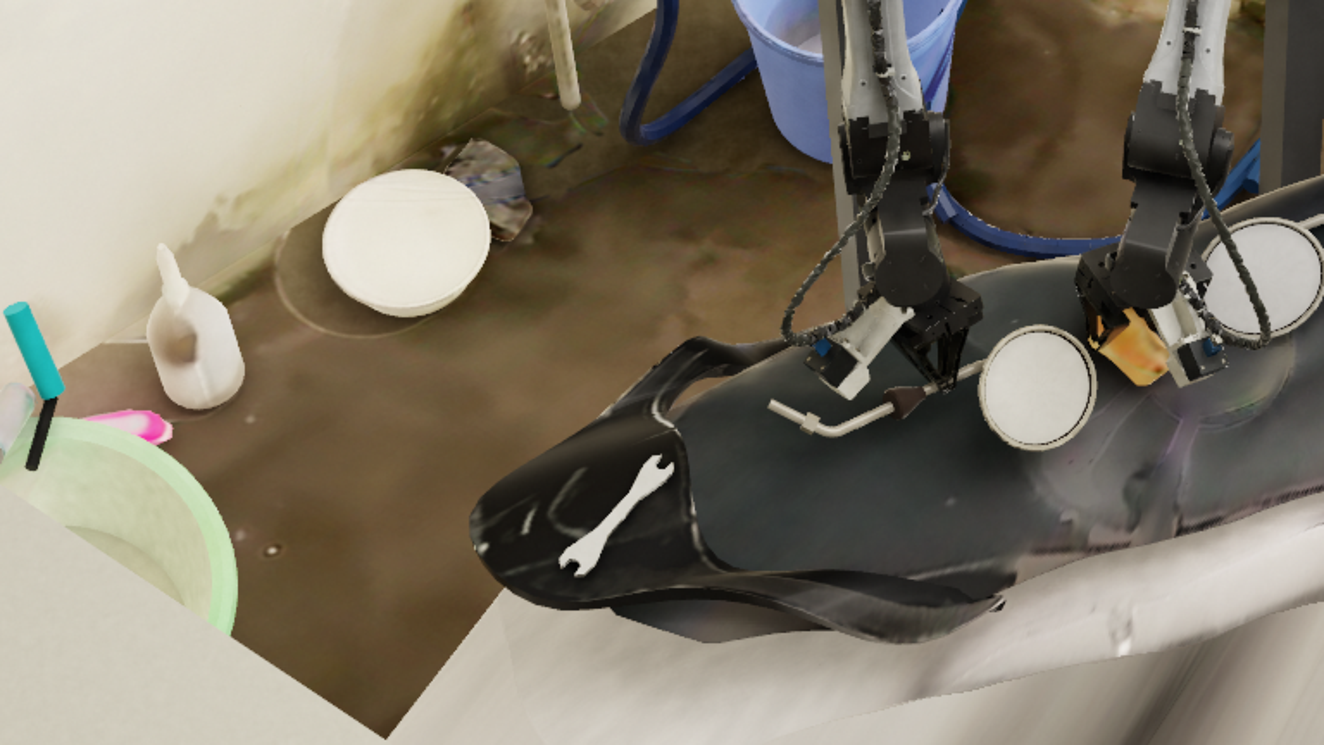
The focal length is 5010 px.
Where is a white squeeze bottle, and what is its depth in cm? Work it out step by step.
Location: (185, 325)
Edges: (146, 338), (227, 311)
Apparent size = sqrt((227 - 146)^2 + (338 - 311)^2) = 85 px
True size ≈ 8.9 cm
Depth = focal length * true size / apparent size = 5010 * 8.9 / 85 = 524.6 cm
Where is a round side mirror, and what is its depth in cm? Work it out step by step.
Location: (1045, 414)
Edges: (1003, 339), (1072, 436)
Apparent size = sqrt((1072 - 1003)^2 + (436 - 339)^2) = 119 px
True size ≈ 10.4 cm
Depth = focal length * true size / apparent size = 5010 * 10.4 / 119 = 437.8 cm
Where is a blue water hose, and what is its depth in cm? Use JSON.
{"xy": [654, 133], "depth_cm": 546.1}
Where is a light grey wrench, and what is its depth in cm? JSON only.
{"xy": [581, 554], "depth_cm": 418.9}
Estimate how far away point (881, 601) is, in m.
4.190
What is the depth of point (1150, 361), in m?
4.311
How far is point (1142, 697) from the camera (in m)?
4.300
